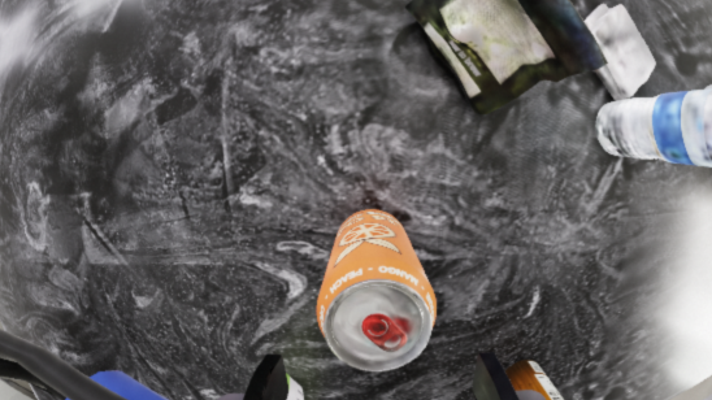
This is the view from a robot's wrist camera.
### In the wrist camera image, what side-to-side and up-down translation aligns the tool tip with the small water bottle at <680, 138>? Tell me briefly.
You'd go 24.2 centimeters right and 12.9 centimeters up.

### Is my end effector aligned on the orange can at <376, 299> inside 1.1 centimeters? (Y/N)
N

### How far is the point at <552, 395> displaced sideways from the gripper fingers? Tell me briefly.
Roughly 19.0 centimeters right for the point at <552, 395>.

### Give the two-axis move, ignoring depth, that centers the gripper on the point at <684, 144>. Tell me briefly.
Adjust 24.5 centimeters right and 12.4 centimeters up.

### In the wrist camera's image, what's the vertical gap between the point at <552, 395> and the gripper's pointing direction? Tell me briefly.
The point at <552, 395> is 14.0 centimeters down.

